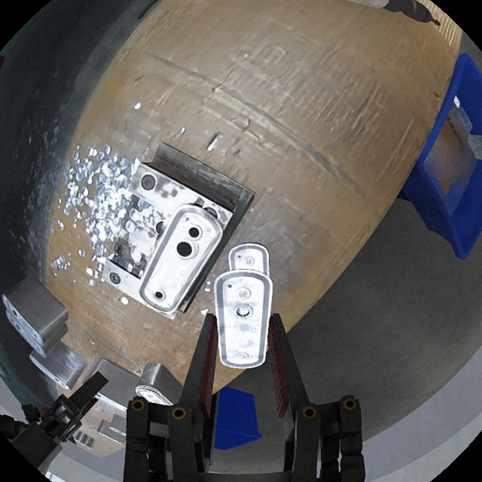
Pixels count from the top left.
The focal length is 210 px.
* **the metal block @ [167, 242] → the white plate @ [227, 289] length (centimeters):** 5.7
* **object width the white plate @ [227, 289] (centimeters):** 3.6
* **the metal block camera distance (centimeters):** 14.9
